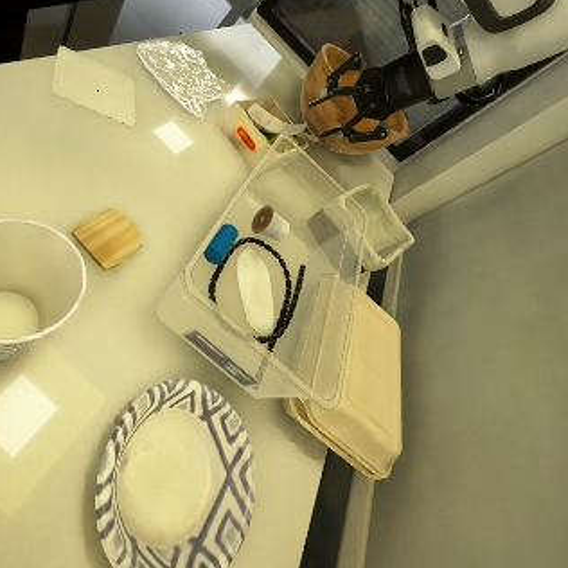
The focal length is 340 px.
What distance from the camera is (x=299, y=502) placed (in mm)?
436

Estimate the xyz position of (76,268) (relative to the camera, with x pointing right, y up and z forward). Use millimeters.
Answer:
(-161, 13, 237)

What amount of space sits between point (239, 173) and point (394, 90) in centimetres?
27.3

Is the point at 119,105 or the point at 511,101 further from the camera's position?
the point at 511,101

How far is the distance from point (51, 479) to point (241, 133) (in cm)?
54.7

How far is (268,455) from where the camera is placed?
42.8cm

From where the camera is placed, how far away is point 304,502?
1.446ft

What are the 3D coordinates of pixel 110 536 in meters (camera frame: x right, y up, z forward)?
(-0.131, -0.178, 0.264)

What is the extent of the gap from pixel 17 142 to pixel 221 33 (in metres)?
0.678

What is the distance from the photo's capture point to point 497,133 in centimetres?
81.7

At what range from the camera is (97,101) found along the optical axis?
1.398ft

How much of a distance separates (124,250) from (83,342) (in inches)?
4.36

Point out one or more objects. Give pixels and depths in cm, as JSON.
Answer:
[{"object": "clear plastic bin", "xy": [297, 195], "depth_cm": 57.9}, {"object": "clear plastic bag", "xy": [184, 83], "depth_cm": 54.0}, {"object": "paper cup", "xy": [18, 304], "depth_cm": 28.3}, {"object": "light wooden coaster", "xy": [115, 234], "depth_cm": 37.2}, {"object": "white coffee pod", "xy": [272, 223], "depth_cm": 52.8}, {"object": "patterned paper dish", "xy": [155, 513], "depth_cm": 32.3}]

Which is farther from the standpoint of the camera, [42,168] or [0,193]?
[42,168]

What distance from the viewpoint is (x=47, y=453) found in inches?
10.93

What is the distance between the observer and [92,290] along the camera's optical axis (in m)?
0.341

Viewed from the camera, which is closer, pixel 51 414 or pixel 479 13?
pixel 51 414

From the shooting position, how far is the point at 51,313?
0.269m
